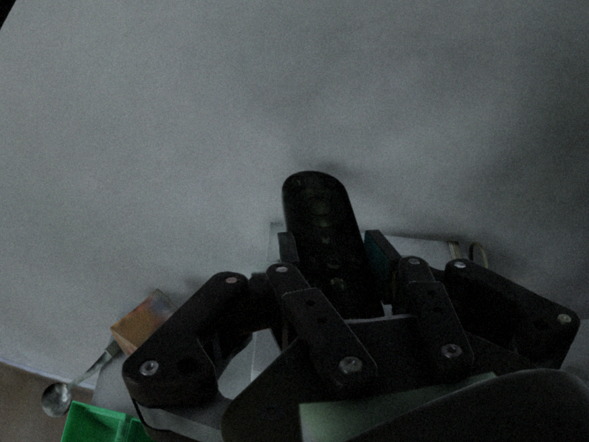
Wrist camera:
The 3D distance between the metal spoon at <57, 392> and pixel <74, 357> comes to 0.43 m.
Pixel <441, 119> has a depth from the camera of 0.19 m.
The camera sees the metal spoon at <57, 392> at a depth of 0.23 m.
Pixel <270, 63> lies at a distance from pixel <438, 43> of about 0.09 m.
